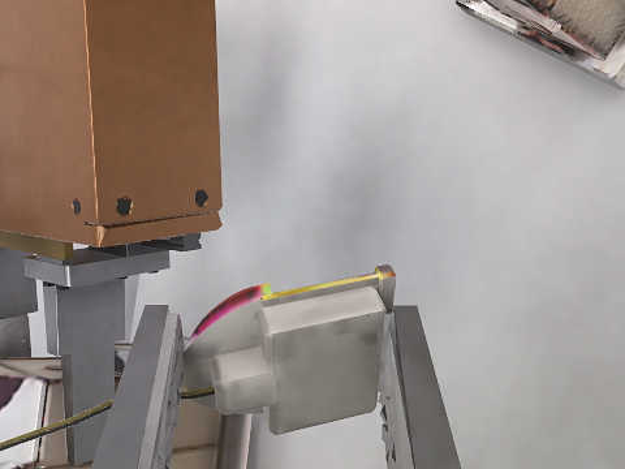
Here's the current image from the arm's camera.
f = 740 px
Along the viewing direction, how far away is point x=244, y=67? 0.383 m.
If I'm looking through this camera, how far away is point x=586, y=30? 0.227 m.
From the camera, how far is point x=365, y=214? 0.318 m.
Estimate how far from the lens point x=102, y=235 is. 0.195 m.
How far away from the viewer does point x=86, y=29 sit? 0.187 m.
